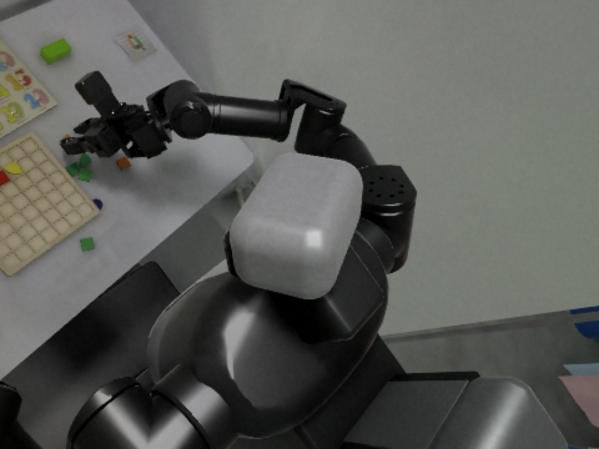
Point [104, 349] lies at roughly 142.2 cm from the camera.
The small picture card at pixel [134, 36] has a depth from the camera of 124.7 cm.
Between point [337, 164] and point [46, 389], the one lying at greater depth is point [46, 389].
